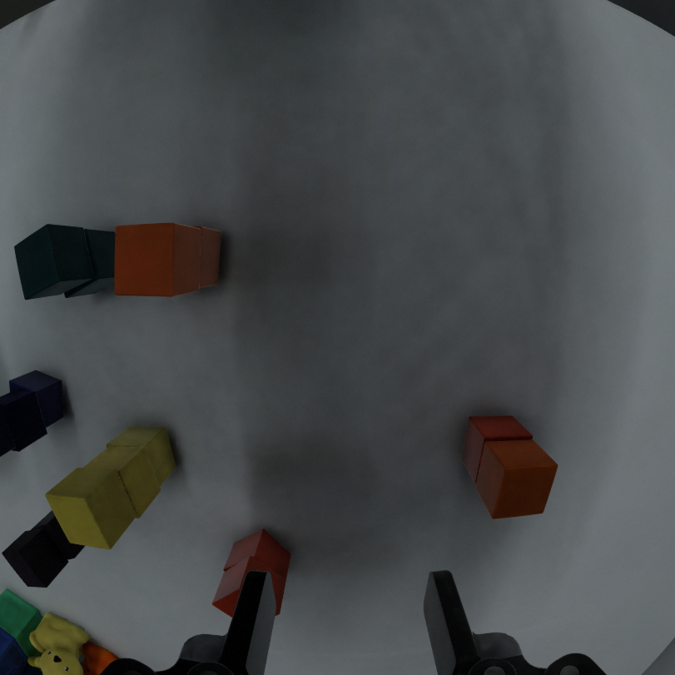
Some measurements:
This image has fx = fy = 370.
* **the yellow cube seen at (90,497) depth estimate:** 11.1 centimeters
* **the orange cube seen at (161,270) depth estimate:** 11.7 centimeters
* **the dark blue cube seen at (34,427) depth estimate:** 15.0 centimeters
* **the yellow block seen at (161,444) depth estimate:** 17.6 centimeters
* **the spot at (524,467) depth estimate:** 12.8 centimeters
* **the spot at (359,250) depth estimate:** 16.4 centimeters
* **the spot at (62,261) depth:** 12.1 centimeters
